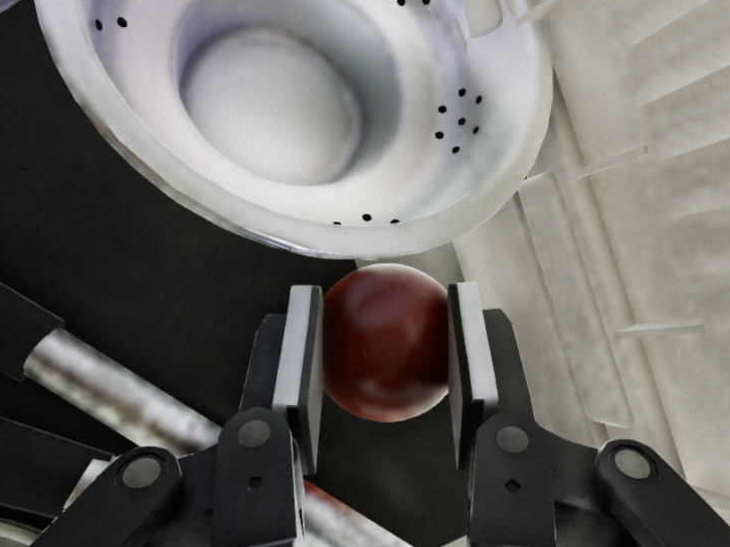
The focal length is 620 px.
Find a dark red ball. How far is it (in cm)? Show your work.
Pixel: (402, 331)
Edges: (385, 263), (385, 422)
Size in pixels = 422 - 263 = 159 px
Physical size ~ 3.6 cm
Depth = focal length * physical size / size in pixels = 620 * 3.6 / 159 = 14.0 cm
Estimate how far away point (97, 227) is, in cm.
15.3
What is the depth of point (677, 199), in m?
0.121
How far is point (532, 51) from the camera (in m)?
0.137
